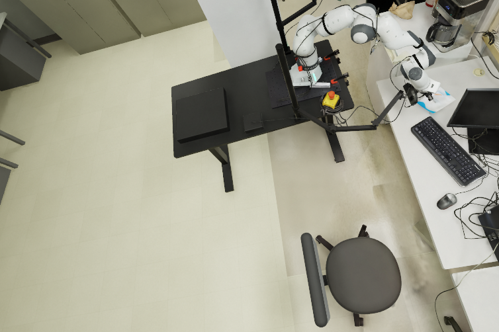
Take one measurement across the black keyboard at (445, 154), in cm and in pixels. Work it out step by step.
Physical size: about 16.7 cm
Endpoints: (438, 162), (457, 142)
Apparent size = sqrt((457 - 438)^2 + (162 - 142)^2) = 28 px
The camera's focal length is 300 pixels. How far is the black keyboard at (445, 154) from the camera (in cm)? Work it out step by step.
Depth = focal length * physical size / apparent size = 300 * 16.7 / 28 = 178.9 cm
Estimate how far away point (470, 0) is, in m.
1.631
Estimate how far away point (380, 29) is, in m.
1.433
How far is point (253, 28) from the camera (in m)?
2.113
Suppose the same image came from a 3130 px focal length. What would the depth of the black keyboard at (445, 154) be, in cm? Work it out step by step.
Depth = focal length * physical size / apparent size = 3130 * 16.7 / 28 = 1866.8 cm
